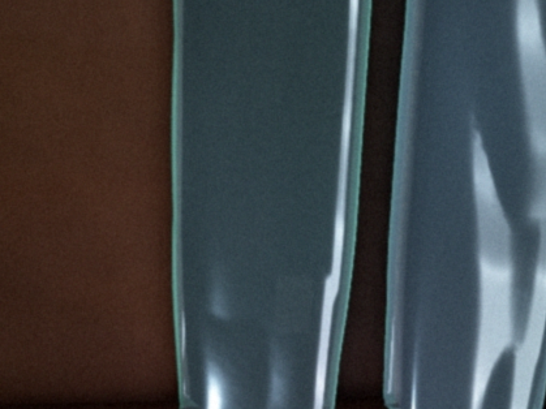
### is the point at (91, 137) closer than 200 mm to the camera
no

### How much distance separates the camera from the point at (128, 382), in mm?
299

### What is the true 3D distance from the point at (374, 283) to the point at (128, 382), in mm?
92

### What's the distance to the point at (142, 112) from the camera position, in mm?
278

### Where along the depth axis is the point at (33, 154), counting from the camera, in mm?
278

